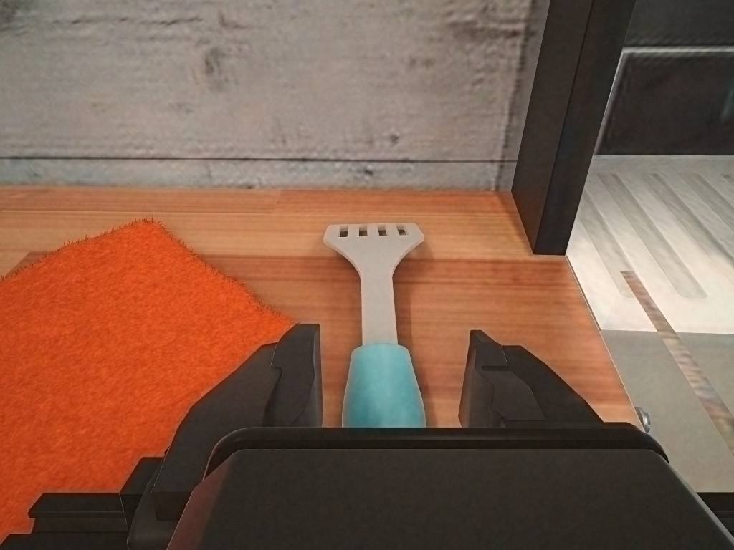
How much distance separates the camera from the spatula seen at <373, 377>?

Approximately 10.7 cm

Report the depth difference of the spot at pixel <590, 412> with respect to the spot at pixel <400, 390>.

Approximately -3.9 cm

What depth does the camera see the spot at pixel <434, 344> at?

Approximately 13.4 cm

